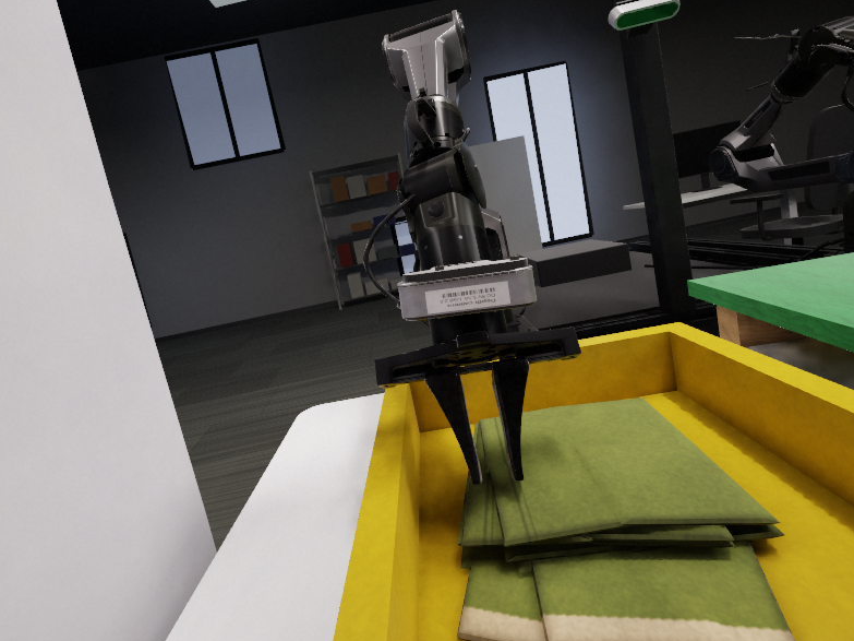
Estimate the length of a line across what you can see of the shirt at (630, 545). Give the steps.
Physical span ≈ 17.4 cm
Opposite edges: (461, 563), (779, 530)
Apparent span = √((779 - 461)² + (563 - 530)²) = 320 px
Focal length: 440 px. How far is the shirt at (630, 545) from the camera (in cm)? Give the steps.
Depth = focal length · physical span / apparent span = 440 · 17.4 / 320 = 23.9 cm
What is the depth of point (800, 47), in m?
0.695
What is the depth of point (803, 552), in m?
0.233
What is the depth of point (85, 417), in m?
0.280
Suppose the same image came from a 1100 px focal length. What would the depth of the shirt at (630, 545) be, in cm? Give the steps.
Depth = focal length · physical span / apparent span = 1100 · 17.4 / 320 = 59.8 cm
